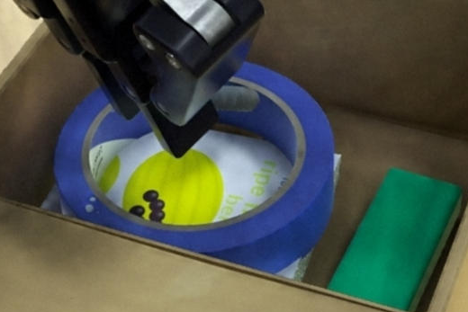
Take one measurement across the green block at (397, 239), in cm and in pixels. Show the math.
Physical span ≈ 3.0 cm
Edges: (361, 223), (438, 258)
Apparent span = √((438 - 361)² + (258 - 223)²) = 85 px
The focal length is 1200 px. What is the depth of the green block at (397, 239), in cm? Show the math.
Distance = focal length · physical span / apparent span = 1200 · 3.0 / 85 = 42.4 cm
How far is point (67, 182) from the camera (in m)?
0.428
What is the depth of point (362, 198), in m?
0.462
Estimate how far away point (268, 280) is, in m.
0.353
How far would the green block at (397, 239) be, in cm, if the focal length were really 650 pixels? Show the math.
Distance = focal length · physical span / apparent span = 650 · 3.0 / 85 = 22.9 cm
